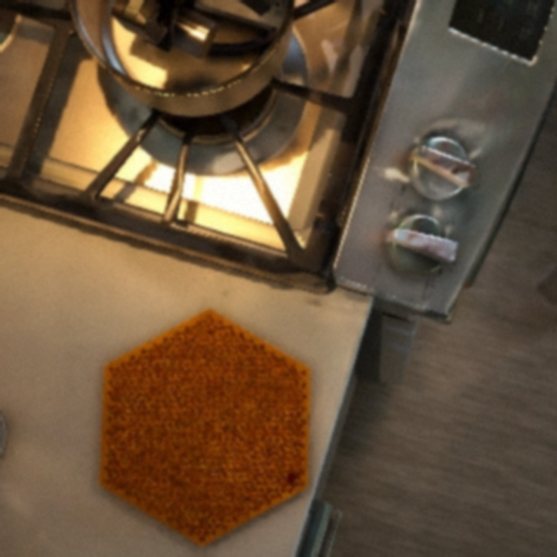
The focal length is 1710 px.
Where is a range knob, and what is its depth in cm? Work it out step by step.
Pixel: (423, 256)
Edge pixels: (395, 267), (441, 226)
Size in the image = sqrt((441 - 395)^2 + (267 - 226)^2) = 62 px
Physical size: about 5.3 cm
Depth = focal length * physical size / size in the image = 1710 * 5.3 / 62 = 146.2 cm
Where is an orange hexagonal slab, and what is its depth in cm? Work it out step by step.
Pixel: (228, 420)
Edge pixels: (104, 366), (306, 487)
Size in the image = sqrt((306 - 104)^2 + (487 - 366)^2) = 235 px
Physical size: about 19.4 cm
Depth = focal length * physical size / size in the image = 1710 * 19.4 / 235 = 141.2 cm
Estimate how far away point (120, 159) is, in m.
1.390
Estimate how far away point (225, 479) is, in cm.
139.8
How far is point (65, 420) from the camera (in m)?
1.403
